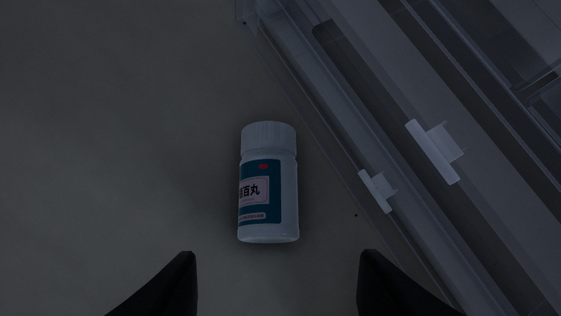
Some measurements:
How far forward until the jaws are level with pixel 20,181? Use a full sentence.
The along-axis distance from the fingertips to pixel 20,181 works out to 4.1 in.
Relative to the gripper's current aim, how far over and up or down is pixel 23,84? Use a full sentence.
To face pixel 23,84 head-on, the hand should translate 6.8 in to the left and 2.1 in up.
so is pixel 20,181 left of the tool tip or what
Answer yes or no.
yes
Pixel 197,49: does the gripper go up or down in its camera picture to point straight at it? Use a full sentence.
In the gripper's camera frame, the direction toward pixel 197,49 is up.
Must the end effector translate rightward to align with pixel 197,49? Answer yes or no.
no
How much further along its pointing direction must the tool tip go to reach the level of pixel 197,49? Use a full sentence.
Looking down the gripper's axis, the fingertips are behind pixel 197,49 by 6.9 in.
